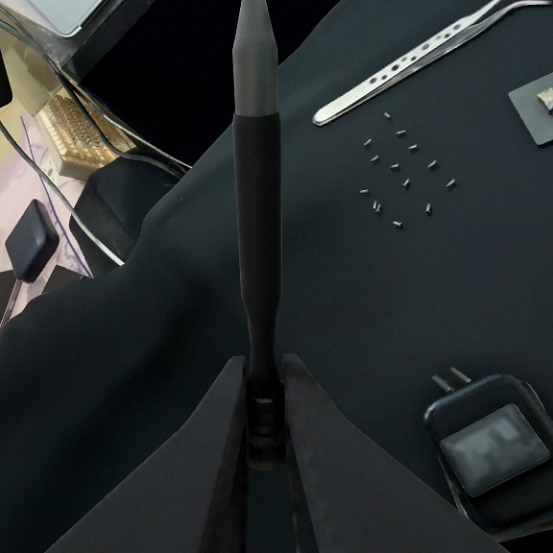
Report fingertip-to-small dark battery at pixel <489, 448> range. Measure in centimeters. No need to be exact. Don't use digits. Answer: Eight centimetres.
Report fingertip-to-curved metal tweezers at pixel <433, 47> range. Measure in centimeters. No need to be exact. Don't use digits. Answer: Twenty-one centimetres.
